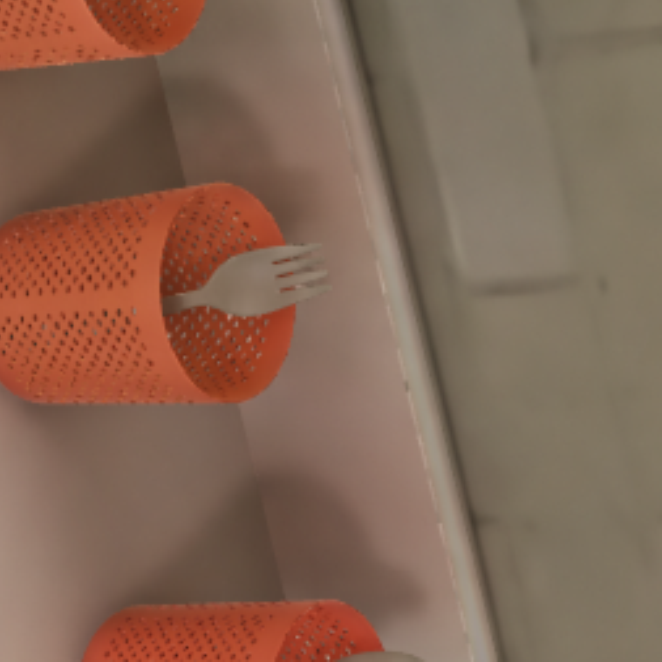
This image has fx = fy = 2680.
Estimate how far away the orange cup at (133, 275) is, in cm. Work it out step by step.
Actual size: about 8.7 cm
Edges: (133, 196), (133, 402)
Size in pixels = 402 - 196 = 206 px
Distance from the camera = focal length * actual size / size in pixels = 2680 * 8.7 / 206 = 113.2 cm
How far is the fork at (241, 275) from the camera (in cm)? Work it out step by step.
Actual size: about 2.7 cm
Edges: (236, 253), (251, 316)
Size in pixels = sqrt((251 - 236)^2 + (316 - 253)^2) = 65 px
Distance from the camera = focal length * actual size / size in pixels = 2680 * 2.7 / 65 = 111.3 cm
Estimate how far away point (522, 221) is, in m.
1.186
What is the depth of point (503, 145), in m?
1.182
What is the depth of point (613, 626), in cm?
121.0
